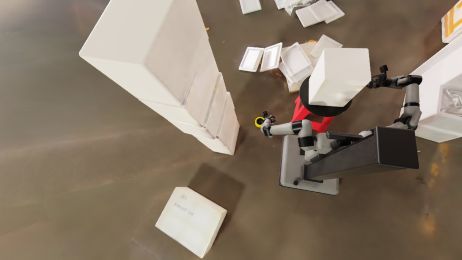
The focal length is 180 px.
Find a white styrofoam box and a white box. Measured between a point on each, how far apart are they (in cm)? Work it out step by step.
White styrofoam box: pixel (330, 70), depth: about 105.9 cm
White box: pixel (184, 223), depth: about 152.9 cm
Offset across the image: about 152.8 cm
Depth offset = 152.9 - 105.9 = 47.0 cm
Straight-line distance = sqrt(offset across the image^2 + depth offset^2) = sqrt(152.8^2 + 47.0^2) = 159.9 cm
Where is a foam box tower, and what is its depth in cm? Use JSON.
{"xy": [209, 74], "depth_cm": 86.7}
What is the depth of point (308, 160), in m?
1.390
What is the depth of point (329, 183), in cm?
148.2
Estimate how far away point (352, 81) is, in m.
1.027
